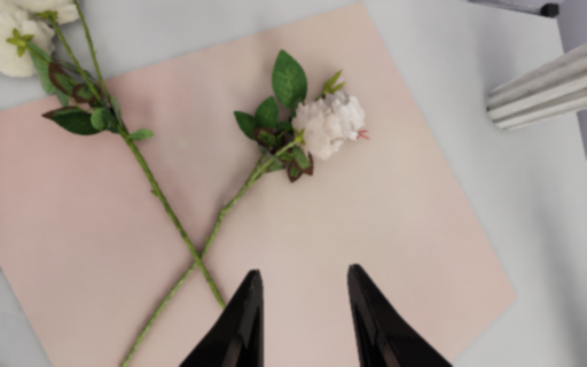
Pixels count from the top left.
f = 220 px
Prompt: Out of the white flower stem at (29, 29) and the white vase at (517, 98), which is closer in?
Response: white flower stem

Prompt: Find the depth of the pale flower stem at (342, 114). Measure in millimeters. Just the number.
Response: 251

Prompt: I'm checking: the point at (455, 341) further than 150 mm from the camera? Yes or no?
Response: yes

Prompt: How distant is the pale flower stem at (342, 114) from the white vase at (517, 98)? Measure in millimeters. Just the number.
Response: 305

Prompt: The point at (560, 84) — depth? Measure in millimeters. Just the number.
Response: 290

